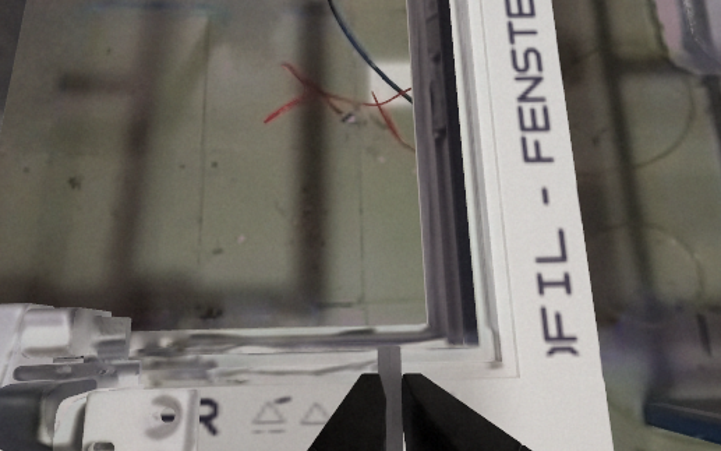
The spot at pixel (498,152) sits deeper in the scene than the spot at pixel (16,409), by 8 centimeters.
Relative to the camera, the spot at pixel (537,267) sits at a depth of 23 centimeters.
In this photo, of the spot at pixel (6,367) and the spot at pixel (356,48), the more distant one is the spot at pixel (356,48).
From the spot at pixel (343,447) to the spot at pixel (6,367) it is 18 centimeters.
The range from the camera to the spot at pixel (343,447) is 6 centimeters.
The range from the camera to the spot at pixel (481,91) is 25 centimeters.
